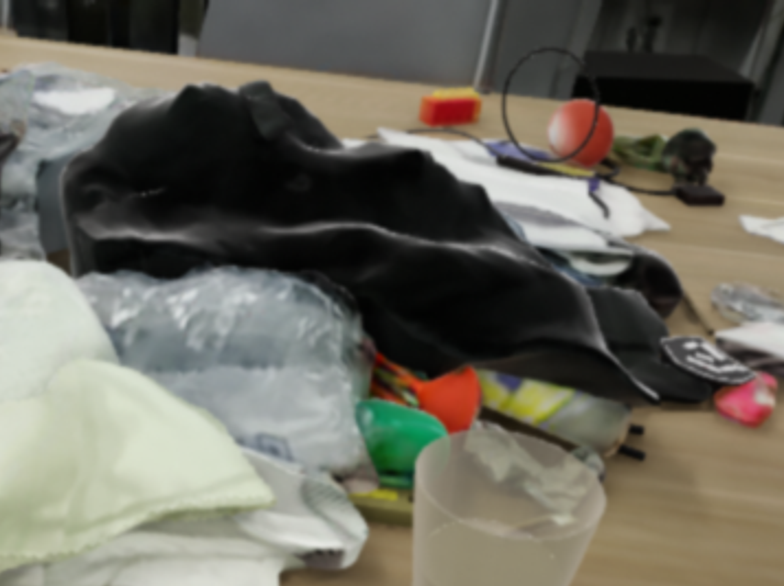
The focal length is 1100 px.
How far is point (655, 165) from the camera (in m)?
1.27
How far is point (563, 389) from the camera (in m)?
0.73
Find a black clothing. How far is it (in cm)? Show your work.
Position in the image: (174, 194)
Edge pixels: (75, 153), (660, 319)
Span in the image = sqrt((660 - 75)^2 + (319 - 153)^2) = 608 px
Physical span: about 47.2 cm
Distance from the camera = focal length * physical span / span in the image = 1100 * 47.2 / 608 = 85.4 cm
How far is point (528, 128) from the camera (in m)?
1.39
